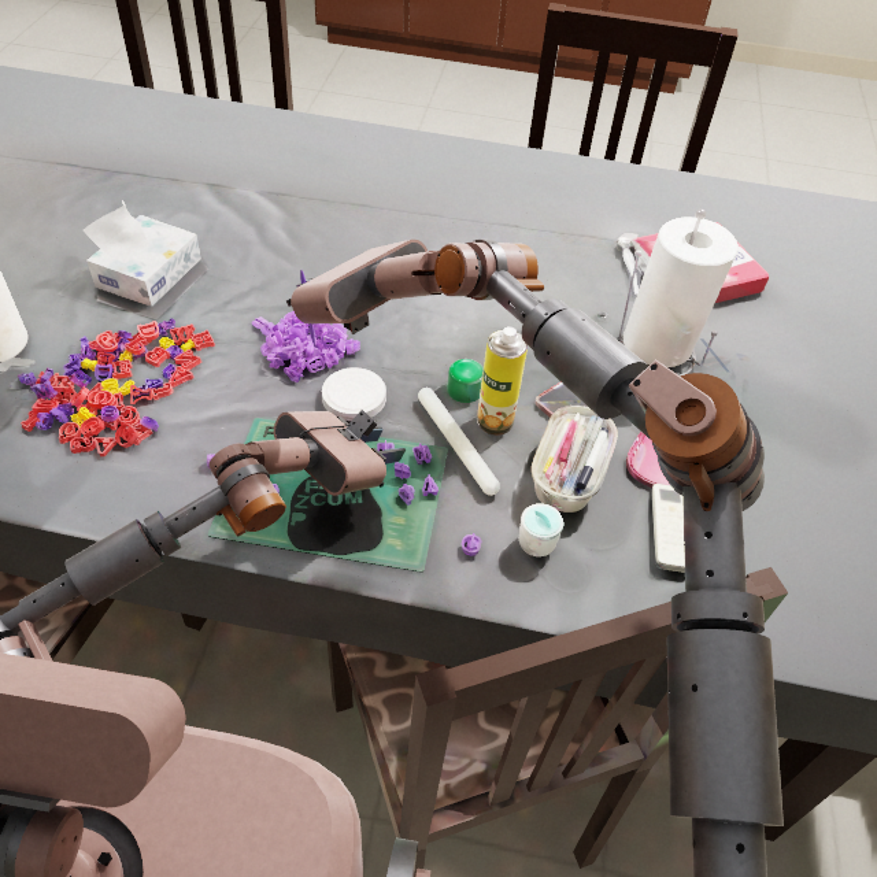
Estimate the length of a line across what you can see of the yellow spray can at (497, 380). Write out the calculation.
True size ≈ 5.6 cm
Edges: (482, 378), (520, 384)
Apparent size = √((520 − 482)² + (384 − 378)²) = 38 px
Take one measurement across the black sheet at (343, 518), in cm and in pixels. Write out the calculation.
True size ≈ 13.0 cm
Edges: (290, 511), (382, 524)
Apparent size = √((382 − 290)² + (524 − 511)²) = 93 px
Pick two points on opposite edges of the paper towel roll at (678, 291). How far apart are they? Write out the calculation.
True size ≈ 11.6 cm
Edges: (644, 276), (712, 307)
Apparent size = √((712 − 644)² + (307 − 276)²) = 75 px
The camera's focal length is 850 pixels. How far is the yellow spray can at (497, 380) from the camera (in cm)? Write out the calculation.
Depth = focal length × true size / apparent size = 850 × 5.6 / 38 = 125.3 cm
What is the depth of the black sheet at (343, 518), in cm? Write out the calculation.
Depth = focal length × true size / apparent size = 850 × 13.0 / 93 = 118.8 cm
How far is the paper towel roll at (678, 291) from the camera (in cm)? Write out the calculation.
Depth = focal length × true size / apparent size = 850 × 11.6 / 75 = 131.5 cm
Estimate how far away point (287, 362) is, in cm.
139.7
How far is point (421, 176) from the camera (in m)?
1.77
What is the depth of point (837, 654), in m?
1.11
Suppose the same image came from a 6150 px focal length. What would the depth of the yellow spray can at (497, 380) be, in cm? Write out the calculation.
Depth = focal length × true size / apparent size = 6150 × 5.6 / 38 = 906.3 cm
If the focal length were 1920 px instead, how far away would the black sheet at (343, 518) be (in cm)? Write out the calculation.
Depth = focal length × true size / apparent size = 1920 × 13.0 / 93 = 268.4 cm
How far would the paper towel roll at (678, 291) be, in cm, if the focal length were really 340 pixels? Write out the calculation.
Depth = focal length × true size / apparent size = 340 × 11.6 / 75 = 52.6 cm
